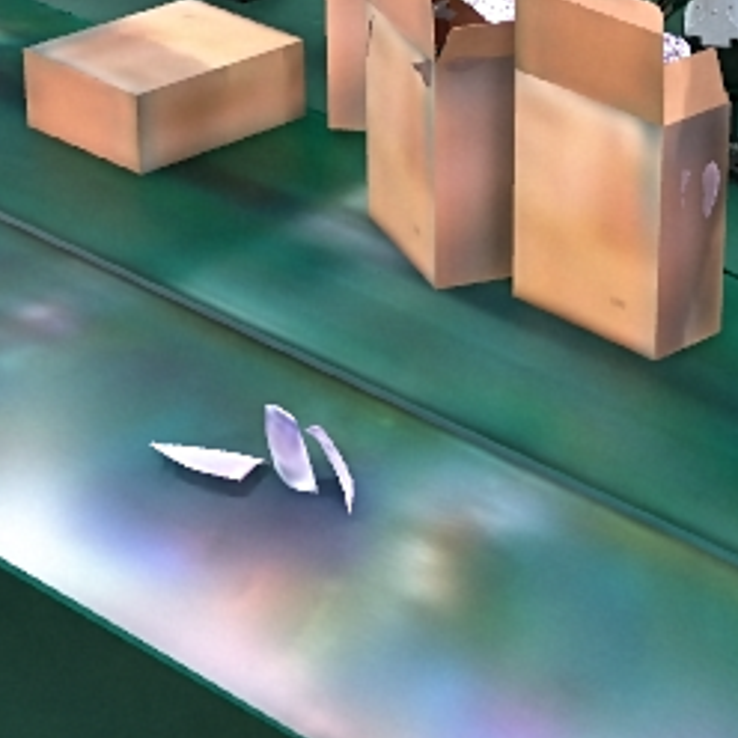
[request] From end to end, how long is the closed brown box at (129, 102), in m? Round it. Reply in plain English.
[reply] About 0.3 m.
